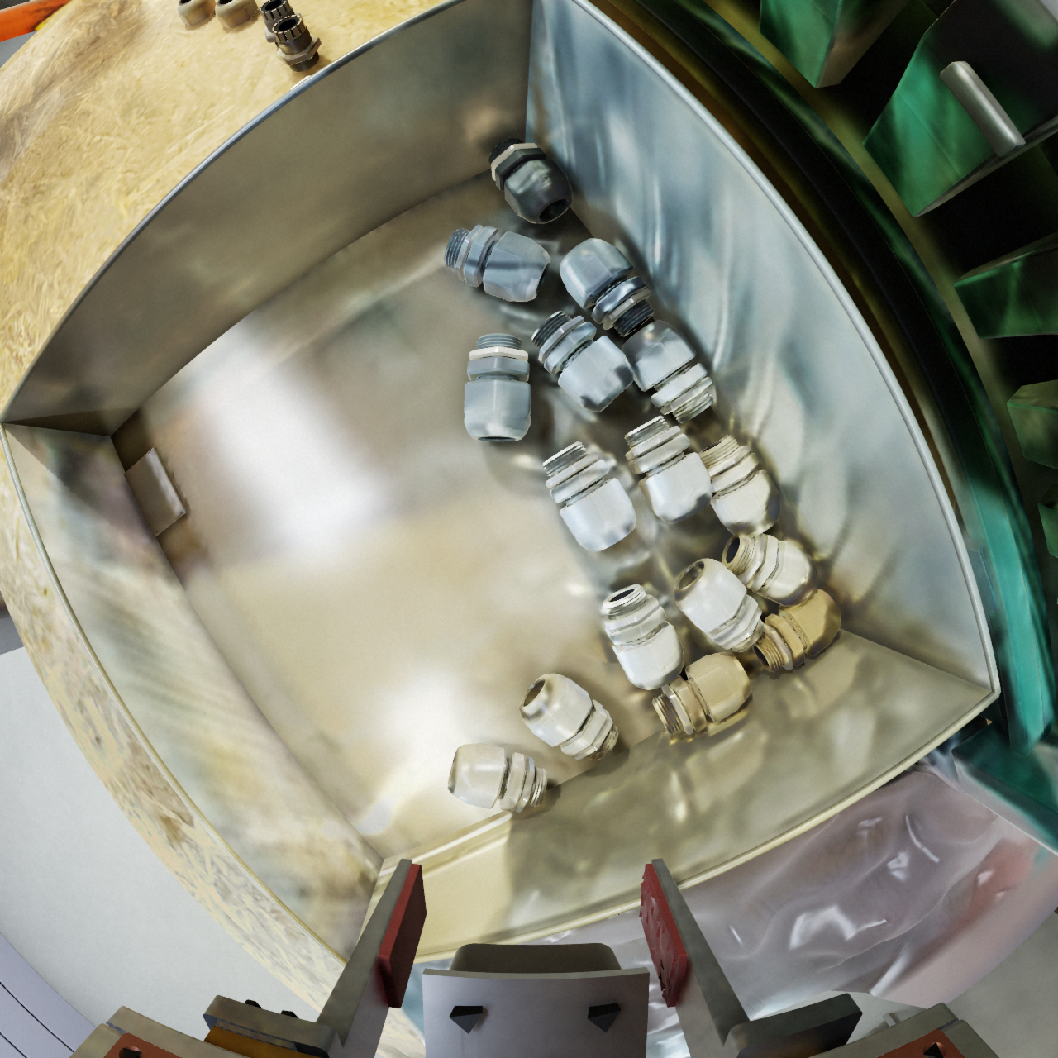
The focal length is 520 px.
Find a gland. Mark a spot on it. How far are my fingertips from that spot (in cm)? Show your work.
Where the fingertips would meet: at (531, 894), depth: about 13.0 cm
Gland: at (589, 727), depth: about 22.5 cm
Ahead = object depth - fingertip depth = 22.5 - 13.0 = 9.5 cm
Right of the fingertips: about 2.7 cm
Down from the fingertips: about -1.9 cm
Distance = sqrt(ahead^2 + right^2 + down^2) = sqrt(9.5^2 + 2.7^2 + (-1.9)^2) = 10.1 cm
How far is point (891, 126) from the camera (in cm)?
8.6
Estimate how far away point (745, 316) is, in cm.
17.1
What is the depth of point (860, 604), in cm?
20.8
